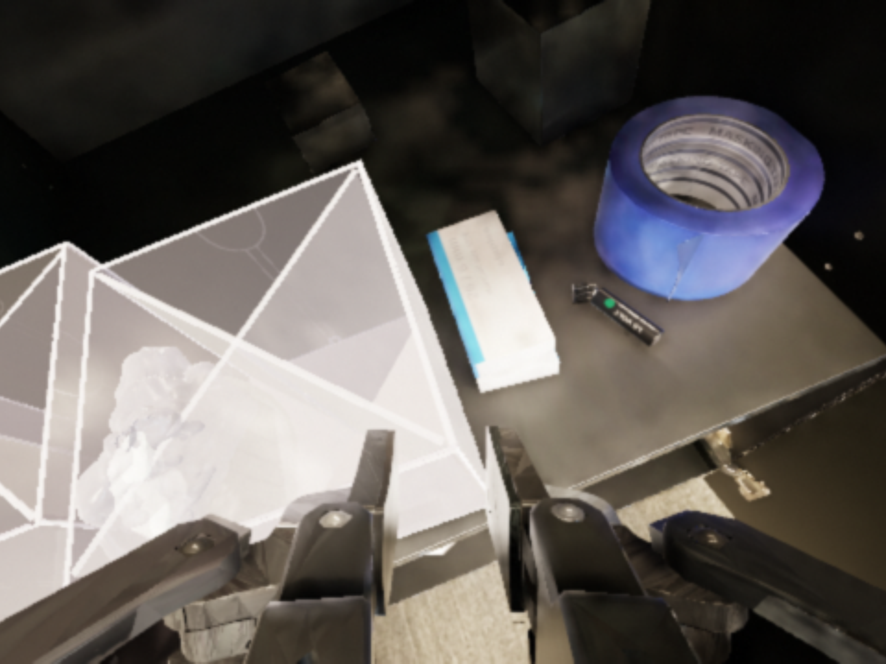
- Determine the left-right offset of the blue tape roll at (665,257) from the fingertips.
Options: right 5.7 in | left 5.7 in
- right 5.7 in
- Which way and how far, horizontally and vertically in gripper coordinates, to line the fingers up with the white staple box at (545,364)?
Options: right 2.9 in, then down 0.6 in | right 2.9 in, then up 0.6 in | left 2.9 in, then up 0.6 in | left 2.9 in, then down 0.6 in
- right 2.9 in, then down 0.6 in
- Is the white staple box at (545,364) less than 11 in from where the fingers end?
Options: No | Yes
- Yes
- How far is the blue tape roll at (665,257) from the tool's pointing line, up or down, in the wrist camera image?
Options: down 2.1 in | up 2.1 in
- up 2.1 in
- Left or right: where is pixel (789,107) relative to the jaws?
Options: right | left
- right
